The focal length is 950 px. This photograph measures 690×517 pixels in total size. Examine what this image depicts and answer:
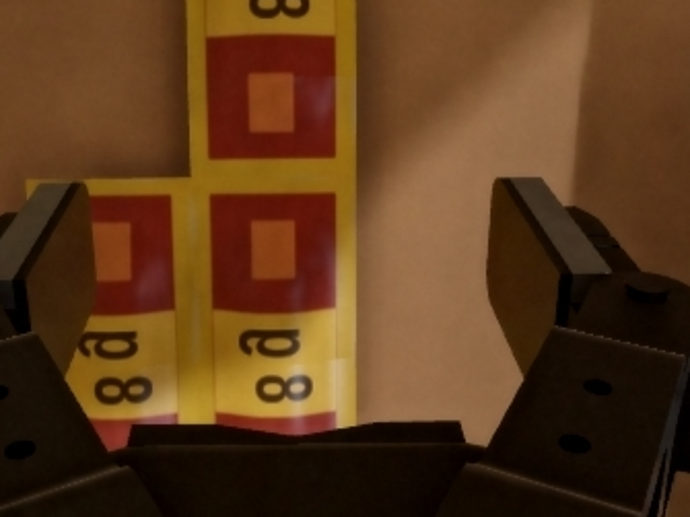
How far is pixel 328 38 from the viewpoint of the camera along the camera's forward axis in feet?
0.725

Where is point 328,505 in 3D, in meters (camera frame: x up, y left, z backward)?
(-0.020, 0.001, -0.080)

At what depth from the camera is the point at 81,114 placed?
9.08 inches

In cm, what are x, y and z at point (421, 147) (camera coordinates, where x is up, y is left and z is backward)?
(2.8, -1.9, -23.8)

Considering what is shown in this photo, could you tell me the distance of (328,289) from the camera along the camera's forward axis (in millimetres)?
236

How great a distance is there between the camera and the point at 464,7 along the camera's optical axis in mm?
231

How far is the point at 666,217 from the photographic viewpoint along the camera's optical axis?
24.5 centimetres

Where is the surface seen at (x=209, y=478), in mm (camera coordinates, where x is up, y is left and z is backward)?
(-19, 12, -82)

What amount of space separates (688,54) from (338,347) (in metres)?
0.113

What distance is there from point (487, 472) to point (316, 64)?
0.162 meters

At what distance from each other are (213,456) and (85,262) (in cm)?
7.1

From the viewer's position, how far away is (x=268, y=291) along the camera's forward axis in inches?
9.15

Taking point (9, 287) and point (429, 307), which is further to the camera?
point (429, 307)

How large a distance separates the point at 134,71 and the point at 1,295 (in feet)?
0.409

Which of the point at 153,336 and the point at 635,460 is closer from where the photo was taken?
the point at 635,460

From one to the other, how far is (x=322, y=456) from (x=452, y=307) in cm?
16.4

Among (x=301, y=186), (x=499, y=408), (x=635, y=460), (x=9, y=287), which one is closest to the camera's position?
(x=635, y=460)

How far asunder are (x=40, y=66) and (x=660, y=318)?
0.171 m

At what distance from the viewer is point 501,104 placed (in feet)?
0.776

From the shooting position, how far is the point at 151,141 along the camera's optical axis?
0.233m

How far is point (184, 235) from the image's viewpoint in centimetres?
23.1

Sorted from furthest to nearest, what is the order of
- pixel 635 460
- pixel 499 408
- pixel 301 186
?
pixel 499 408
pixel 301 186
pixel 635 460
